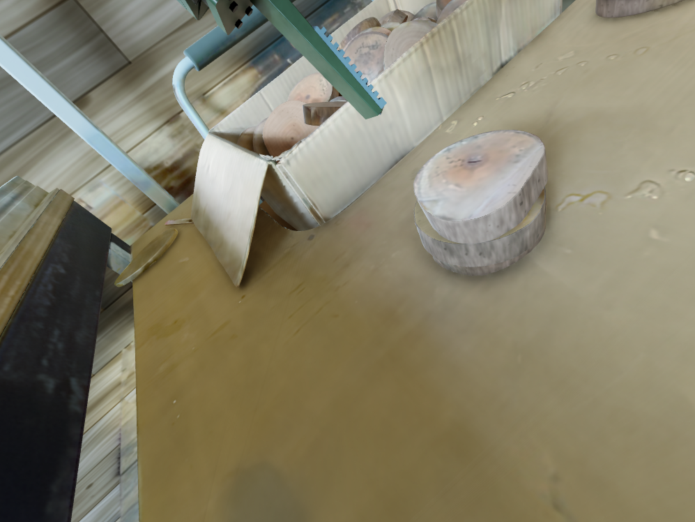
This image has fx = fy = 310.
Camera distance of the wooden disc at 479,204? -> about 5.7 inches
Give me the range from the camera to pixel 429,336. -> about 6.8 inches
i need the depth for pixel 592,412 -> about 4.8 inches
